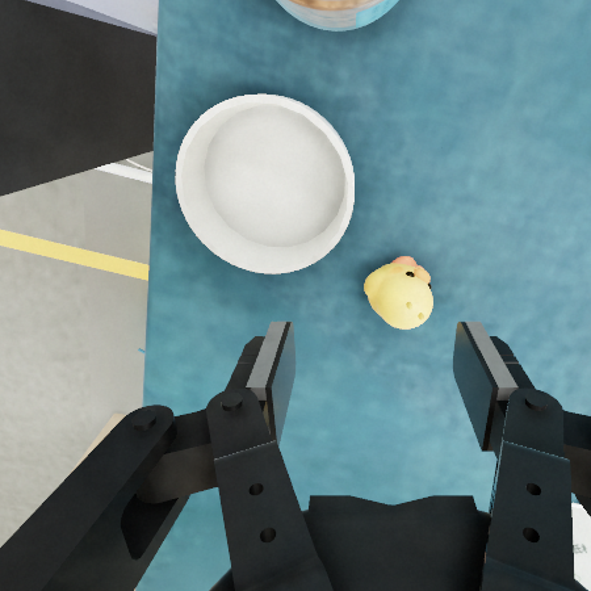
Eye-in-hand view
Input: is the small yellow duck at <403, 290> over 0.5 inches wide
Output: Yes.
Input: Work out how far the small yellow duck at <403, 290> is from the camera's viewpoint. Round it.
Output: 8 inches.
